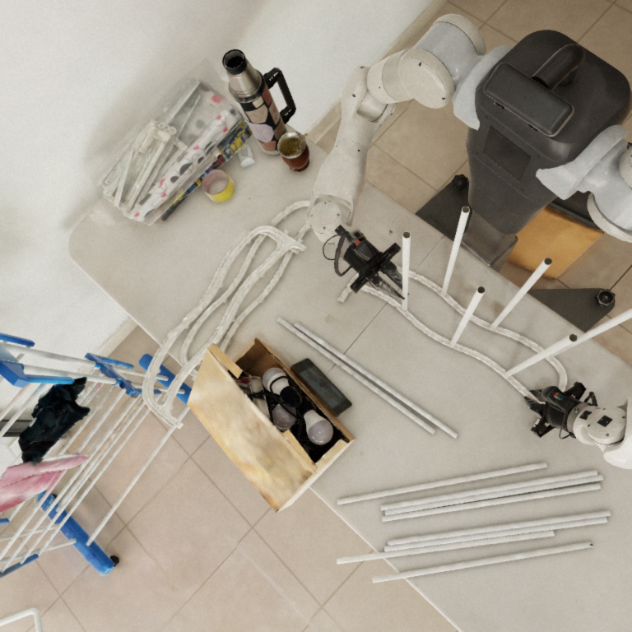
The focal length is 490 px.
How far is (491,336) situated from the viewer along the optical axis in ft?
3.99

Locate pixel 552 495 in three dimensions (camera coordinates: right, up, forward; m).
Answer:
(0.534, -0.406, 1.107)

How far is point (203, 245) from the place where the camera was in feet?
4.65

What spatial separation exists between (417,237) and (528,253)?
2.350ft

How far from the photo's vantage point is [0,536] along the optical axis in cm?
166.1

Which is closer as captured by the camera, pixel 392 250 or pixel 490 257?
pixel 392 250

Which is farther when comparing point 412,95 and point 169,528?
point 169,528

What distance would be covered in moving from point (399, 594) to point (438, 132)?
1.85 meters

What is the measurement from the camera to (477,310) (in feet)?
4.06

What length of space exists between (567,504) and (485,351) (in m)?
0.38

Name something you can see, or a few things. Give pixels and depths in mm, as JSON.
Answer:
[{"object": "clear bag", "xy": [169, 134], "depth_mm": 1325}, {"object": "loose pole", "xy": [573, 517], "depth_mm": 1087}, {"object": "thermos", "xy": [259, 100], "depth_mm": 1205}, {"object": "box", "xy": [272, 469], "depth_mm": 1021}, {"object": "white side support", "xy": [167, 414], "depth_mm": 1277}, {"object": "white pole", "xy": [406, 257], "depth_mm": 846}]

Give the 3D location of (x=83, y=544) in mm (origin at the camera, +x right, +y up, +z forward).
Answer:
(-904, -888, 1905)

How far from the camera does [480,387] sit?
3.920 feet

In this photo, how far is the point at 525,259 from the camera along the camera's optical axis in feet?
6.11

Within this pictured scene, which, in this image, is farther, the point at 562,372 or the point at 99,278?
the point at 99,278

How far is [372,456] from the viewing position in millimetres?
1204

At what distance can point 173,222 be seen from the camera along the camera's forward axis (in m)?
1.45

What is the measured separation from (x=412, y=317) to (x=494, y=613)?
0.69 meters
